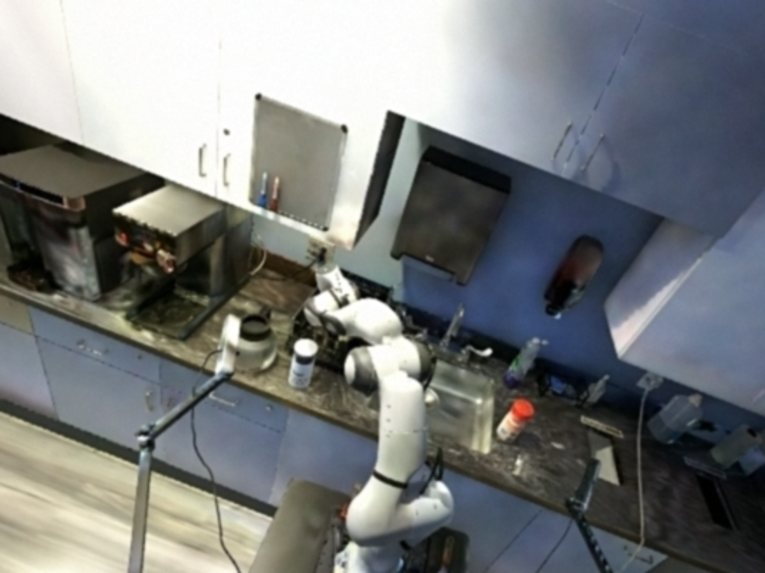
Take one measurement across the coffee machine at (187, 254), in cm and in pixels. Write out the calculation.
Actual size: about 51.8 cm
Edge pixels: (177, 182), (198, 328)
Apparent size = sqrt((198 - 177)^2 + (328 - 182)^2) = 148 px
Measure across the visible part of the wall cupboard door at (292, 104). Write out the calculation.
Actual size: about 49.9 cm
Edge pixels: (219, 88), (384, 126)
Apparent size = sqrt((384 - 219)^2 + (126 - 88)^2) = 169 px
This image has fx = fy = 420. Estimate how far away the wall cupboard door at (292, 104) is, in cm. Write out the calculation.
Distance = focal length * actual size / apparent size = 420 * 49.9 / 169 = 124.0 cm
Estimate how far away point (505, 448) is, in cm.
153.5
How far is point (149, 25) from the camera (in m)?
1.157
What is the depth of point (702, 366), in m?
1.344
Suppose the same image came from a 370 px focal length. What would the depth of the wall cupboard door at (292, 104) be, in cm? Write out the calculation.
Distance = focal length * actual size / apparent size = 370 * 49.9 / 169 = 109.2 cm
